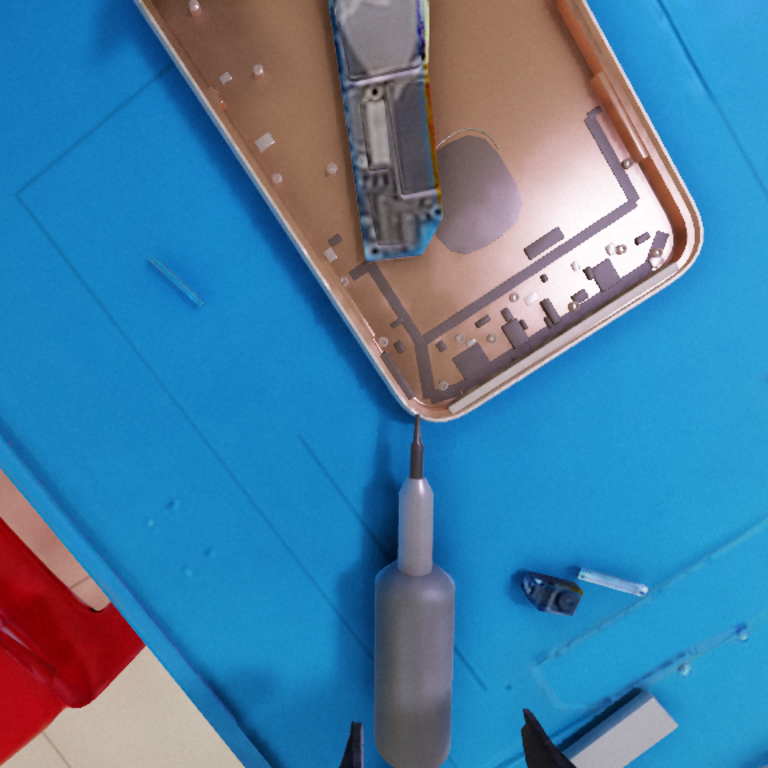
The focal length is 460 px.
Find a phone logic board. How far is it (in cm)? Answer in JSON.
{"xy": [400, 102], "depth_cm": 9.4}
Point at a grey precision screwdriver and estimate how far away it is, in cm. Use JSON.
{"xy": [400, 664], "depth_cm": 9.7}
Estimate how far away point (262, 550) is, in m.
0.11
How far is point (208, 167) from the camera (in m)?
0.10
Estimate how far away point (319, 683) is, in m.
0.12
